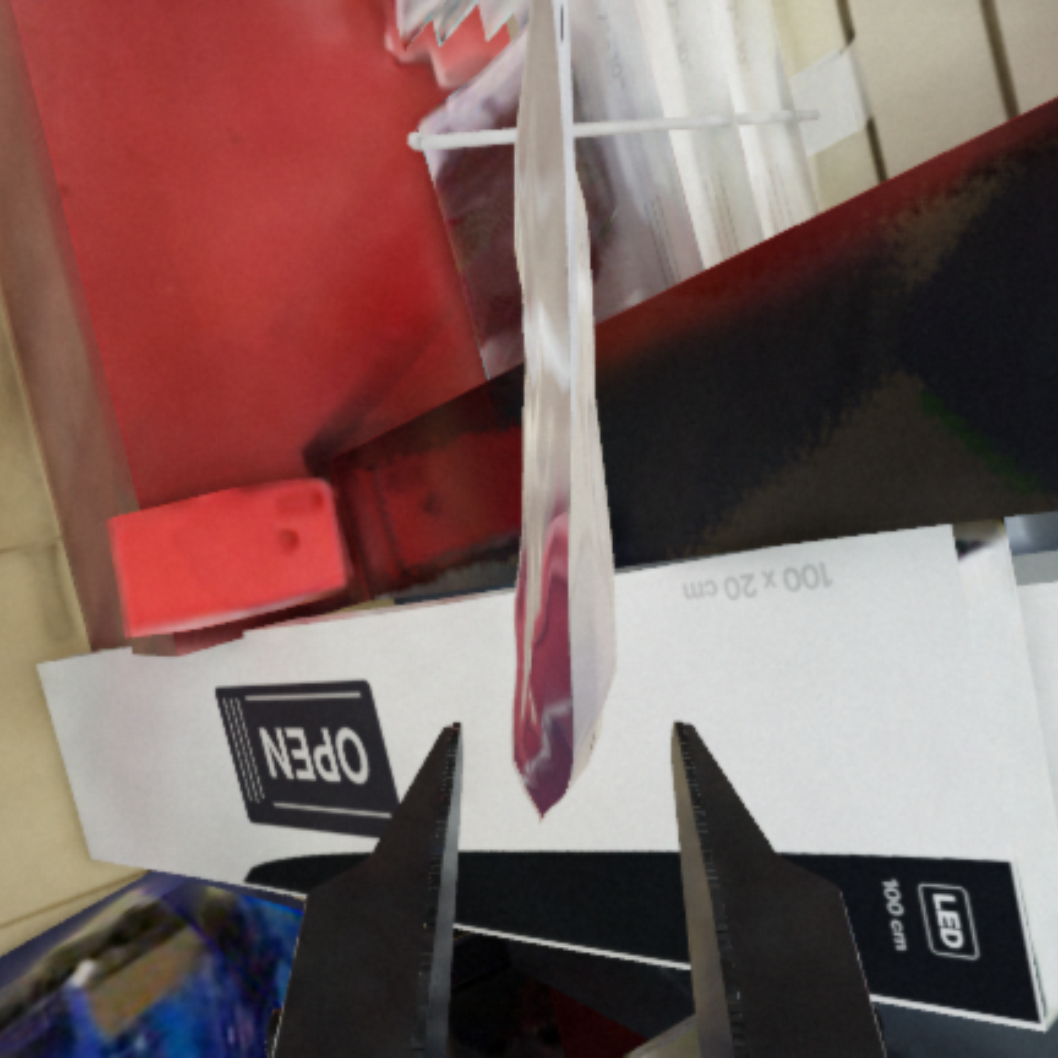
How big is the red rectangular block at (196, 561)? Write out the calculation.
Actual span ≈ 16.2 cm
Opposite edges: (115, 578), (338, 533)
Apparent span = √((338 − 115)² + (578 − 533)²) = 227 px
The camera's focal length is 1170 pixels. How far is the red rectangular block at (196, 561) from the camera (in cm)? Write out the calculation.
Depth = focal length × actual span ÷ apparent span = 1170 × 16.2 ÷ 227 = 83.5 cm
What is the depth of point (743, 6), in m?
0.747
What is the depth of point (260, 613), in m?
0.858
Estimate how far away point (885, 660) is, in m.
0.486
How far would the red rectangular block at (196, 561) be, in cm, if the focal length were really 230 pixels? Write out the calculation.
Depth = focal length × actual span ÷ apparent span = 230 × 16.2 ÷ 227 = 16.4 cm
